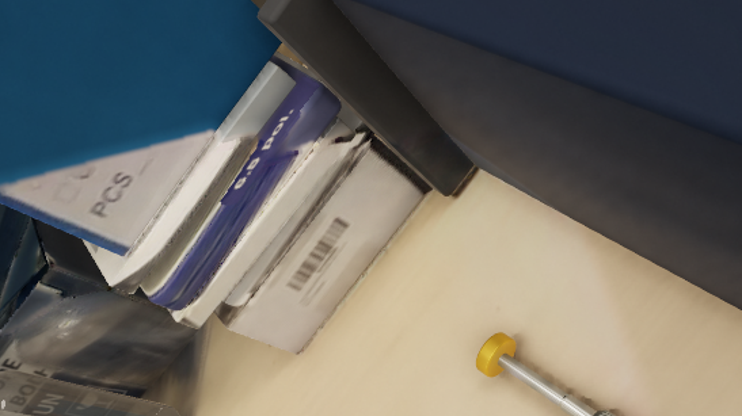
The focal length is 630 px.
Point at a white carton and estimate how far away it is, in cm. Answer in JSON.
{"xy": [330, 247], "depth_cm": 27.9}
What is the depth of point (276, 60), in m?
0.250
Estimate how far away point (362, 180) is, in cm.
26.7
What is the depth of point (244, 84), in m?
0.230
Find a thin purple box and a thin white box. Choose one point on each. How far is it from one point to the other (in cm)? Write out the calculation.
Thin purple box: pixel (196, 251), depth ≈ 24.1 cm
Thin white box: pixel (280, 209), depth ≈ 25.2 cm
Difference in the image plane ≈ 3.6 cm
Depth difference = 25.2 - 24.1 = 1.1 cm
Total distance = √(difference in the image plane² + depth difference²) = √(3.6² + 1.1²) = 3.8 cm
